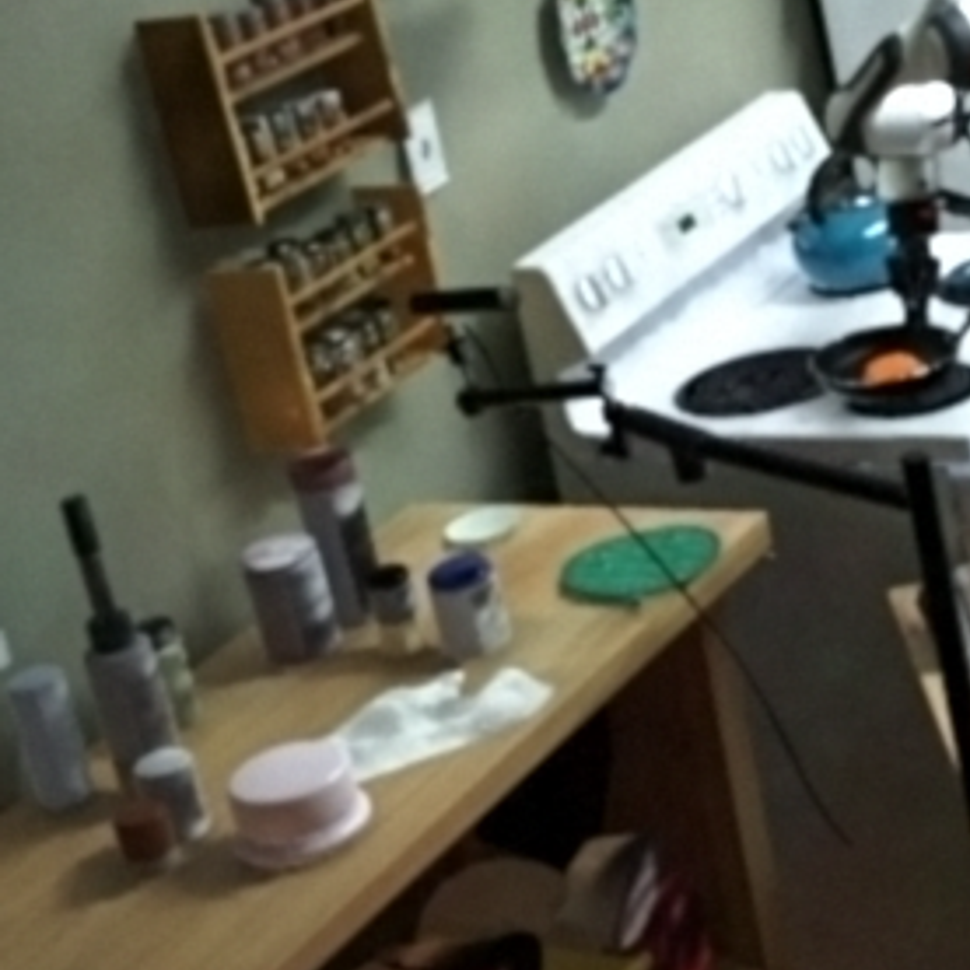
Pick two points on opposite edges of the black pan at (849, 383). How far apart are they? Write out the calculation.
Physical span ≈ 19.5 cm
Edge pixels: (816, 375), (958, 348)
Span in pixels = √((958 - 816)² + (375 - 348)²) = 145 px
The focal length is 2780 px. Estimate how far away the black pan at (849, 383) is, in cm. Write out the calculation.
Distance from the camera = focal length · physical span / span in pixels = 2780 · 19.5 / 145 = 373.9 cm
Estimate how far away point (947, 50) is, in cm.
329.4
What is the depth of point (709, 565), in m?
3.252
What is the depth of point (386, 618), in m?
3.165
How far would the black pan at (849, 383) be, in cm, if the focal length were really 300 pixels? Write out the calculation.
Distance from the camera = focal length · physical span / span in pixels = 300 · 19.5 / 145 = 40.3 cm
